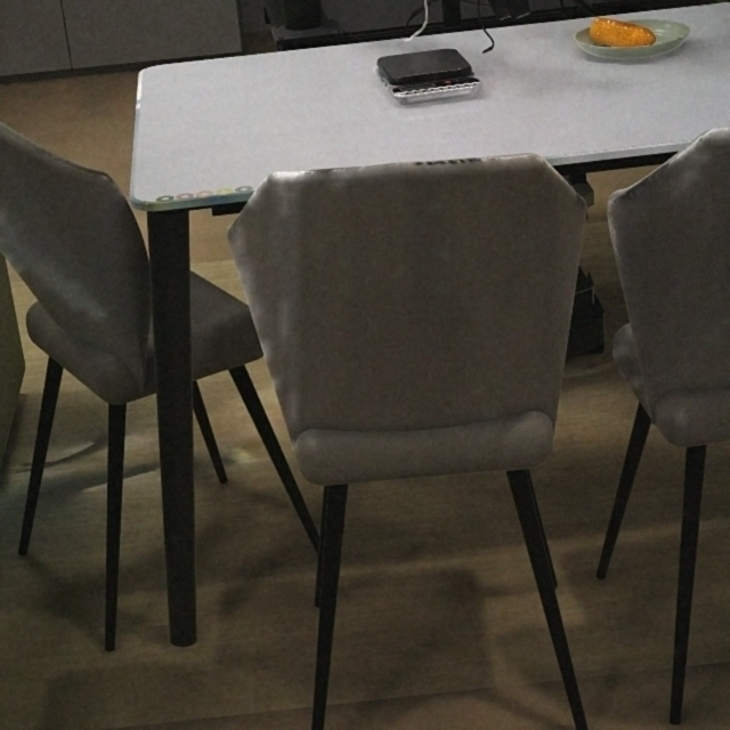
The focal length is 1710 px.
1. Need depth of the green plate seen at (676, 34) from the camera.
Approx. 2.88 m.
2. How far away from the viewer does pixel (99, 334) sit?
Approx. 2.57 m.
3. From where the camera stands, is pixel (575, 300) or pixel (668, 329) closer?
Pixel (668, 329).
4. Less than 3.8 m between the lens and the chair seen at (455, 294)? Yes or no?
Yes.
